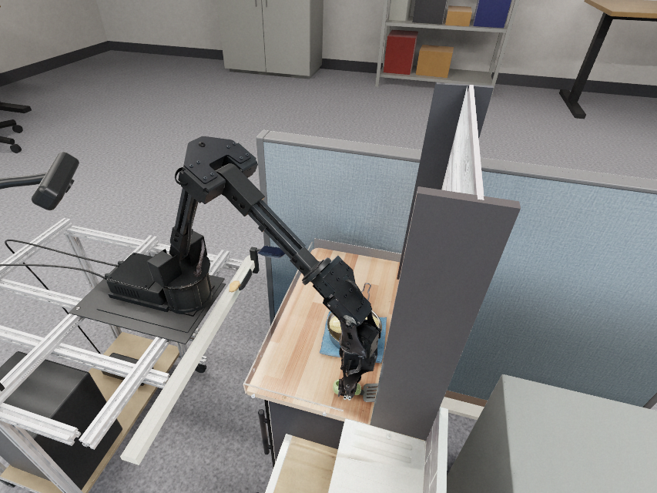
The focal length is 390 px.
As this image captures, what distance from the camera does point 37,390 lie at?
2.670 feet

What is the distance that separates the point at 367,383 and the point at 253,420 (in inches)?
24.87

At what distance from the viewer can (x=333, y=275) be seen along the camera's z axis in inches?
20.19

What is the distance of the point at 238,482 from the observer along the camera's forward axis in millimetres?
1012

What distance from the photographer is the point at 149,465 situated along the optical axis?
1032mm

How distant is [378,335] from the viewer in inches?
21.16

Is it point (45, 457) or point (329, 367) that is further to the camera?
point (45, 457)

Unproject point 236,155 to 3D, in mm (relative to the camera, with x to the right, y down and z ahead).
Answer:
(-125, -124, 526)

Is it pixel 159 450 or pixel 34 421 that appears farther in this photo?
pixel 159 450

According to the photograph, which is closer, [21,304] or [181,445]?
[181,445]

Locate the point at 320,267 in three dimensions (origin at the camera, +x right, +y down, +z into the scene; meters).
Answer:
(-0.011, 0.027, 0.500)

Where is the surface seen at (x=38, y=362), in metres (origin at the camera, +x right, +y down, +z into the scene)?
(-0.512, 0.205, 0.669)

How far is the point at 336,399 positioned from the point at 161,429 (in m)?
0.743

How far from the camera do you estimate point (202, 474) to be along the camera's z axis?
1.021m

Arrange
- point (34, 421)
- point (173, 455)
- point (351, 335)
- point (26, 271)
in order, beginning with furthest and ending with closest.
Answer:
point (26, 271)
point (173, 455)
point (34, 421)
point (351, 335)

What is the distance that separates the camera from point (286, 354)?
69.4 cm

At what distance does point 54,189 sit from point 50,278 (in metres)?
1.449

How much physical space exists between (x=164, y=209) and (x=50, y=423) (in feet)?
5.017

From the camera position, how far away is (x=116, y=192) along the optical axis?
2102 mm

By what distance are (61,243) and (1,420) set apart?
1.364 metres

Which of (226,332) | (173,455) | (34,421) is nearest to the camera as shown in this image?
(34,421)

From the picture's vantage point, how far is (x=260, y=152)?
0.871m

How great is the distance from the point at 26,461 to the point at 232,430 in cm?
48.5
